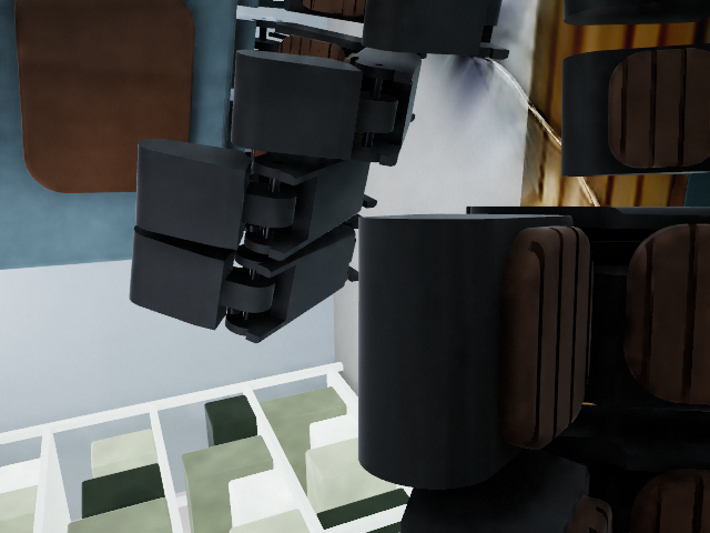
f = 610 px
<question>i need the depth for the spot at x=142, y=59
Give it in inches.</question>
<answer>6.7 inches, roughly.</answer>
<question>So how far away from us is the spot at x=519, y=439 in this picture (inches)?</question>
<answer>Maybe 1.8 inches.</answer>
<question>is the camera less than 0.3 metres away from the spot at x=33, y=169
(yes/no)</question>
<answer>yes</answer>
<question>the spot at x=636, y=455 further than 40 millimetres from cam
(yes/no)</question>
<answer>yes</answer>
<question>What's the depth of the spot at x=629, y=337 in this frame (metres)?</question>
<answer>Maybe 0.061 metres.</answer>
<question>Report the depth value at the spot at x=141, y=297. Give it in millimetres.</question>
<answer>About 156 millimetres.</answer>
